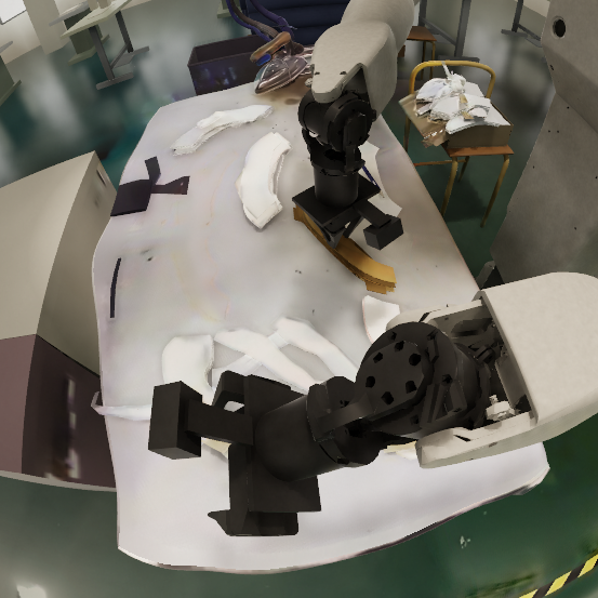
Operator: The yellow chair at (x=463, y=151) — depth in metres?
Robot: 1.180m.
Operator: What's the distance to the tan template at (x=389, y=275) from the camera position in metres?
Robot: 0.504m.
Operator: For this image, determine the depth of the surface at (x=214, y=164). (Unit: metres)
Robot: 0.710m.
Operator: How far is it from the yellow chair at (x=463, y=151) over to the white strip at (x=253, y=345) in metres?
Robot: 1.154m.
Operator: how far away is the white strip at (x=253, y=345) from the camera in this shot
(Unit: metres)
Robot: 0.496m.
